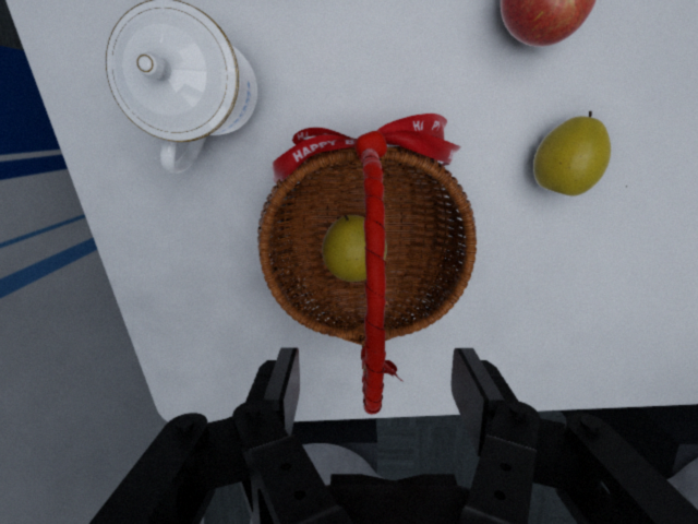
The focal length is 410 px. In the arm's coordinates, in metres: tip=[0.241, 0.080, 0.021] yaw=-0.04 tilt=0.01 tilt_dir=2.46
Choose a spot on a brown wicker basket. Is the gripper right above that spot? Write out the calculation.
Brown wicker basket: pixel (392, 193)
Going straight down, the gripper lands at: (371, 327)
Offset right in the image: about 0.027 m
Offset up in the image: about 0.040 m
Image right, in the arm's axes = (cos(yaw), sin(yaw)) = (cos(-0.04), sin(-0.04)) = (0.999, -0.040)
Image up, in the arm's axes = (-sin(yaw), cos(yaw)) = (0.040, 0.999)
Move = offset right * image right + offset up * image up = 0.027 * (0.999, -0.040) + 0.040 * (0.040, 0.999) = (0.029, 0.039) m
Target = tip + move = (0.241, 0.080) + (0.029, 0.039) = (0.270, 0.119) m
Length of the move = sqrt(0.029^2 + 0.039^2) = 0.049 m
Lined up (within 0.02 m)? 0.049 >= 0.02, so no
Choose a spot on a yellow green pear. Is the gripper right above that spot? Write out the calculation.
Yellow green pear: pixel (579, 166)
Going straight down, the gripper lands at: (371, 327)
Offset right in the image: about 0.179 m
Offset up in the image: about 0.068 m
Image right, in the arm's axes = (cos(yaw), sin(yaw)) = (cos(-0.04), sin(-0.04)) = (0.999, -0.040)
Image up, in the arm's axes = (-sin(yaw), cos(yaw)) = (0.040, 0.999)
Move = offset right * image right + offset up * image up = 0.179 * (0.999, -0.040) + 0.068 * (0.040, 0.999) = (0.182, 0.061) m
Target = tip + move = (0.241, 0.080) + (0.182, 0.061) = (0.423, 0.141) m
Length of the move = sqrt(0.182^2 + 0.061^2) = 0.192 m
Lined up (within 0.02 m)? 0.192 >= 0.02, so no
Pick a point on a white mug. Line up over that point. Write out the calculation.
White mug: pixel (248, 76)
Going straight down, the gripper lands at: (371, 327)
Offset right in the image: about -0.096 m
Offset up in the image: about 0.139 m
Image right, in the arm's axes = (cos(yaw), sin(yaw)) = (cos(-0.04), sin(-0.04)) = (0.999, -0.040)
Image up, in the arm's axes = (-sin(yaw), cos(yaw)) = (0.040, 0.999)
Move = offset right * image right + offset up * image up = -0.096 * (0.999, -0.040) + 0.139 * (0.040, 0.999) = (-0.090, 0.143) m
Target = tip + move = (0.241, 0.080) + (-0.090, 0.143) = (0.151, 0.223) m
Length of the move = sqrt((-0.090)^2 + 0.143^2) = 0.169 m
Lined up before the move (within 0.02 m)? 0.169 >= 0.02, so no
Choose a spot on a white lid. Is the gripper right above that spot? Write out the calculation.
White lid: pixel (160, 95)
Going straight down, the gripper lands at: (371, 327)
Offset right in the image: about -0.138 m
Offset up in the image: about 0.119 m
Image right, in the arm's axes = (cos(yaw), sin(yaw)) = (cos(-0.04), sin(-0.04)) = (0.999, -0.040)
Image up, in the arm's axes = (-sin(yaw), cos(yaw)) = (0.040, 0.999)
Move = offset right * image right + offset up * image up = -0.138 * (0.999, -0.040) + 0.119 * (0.040, 0.999) = (-0.133, 0.124) m
Target = tip + move = (0.241, 0.080) + (-0.133, 0.124) = (0.108, 0.204) m
Length of the move = sqrt((-0.133)^2 + 0.124^2) = 0.182 m
Lined up (within 0.02 m)? 0.182 >= 0.02, so no
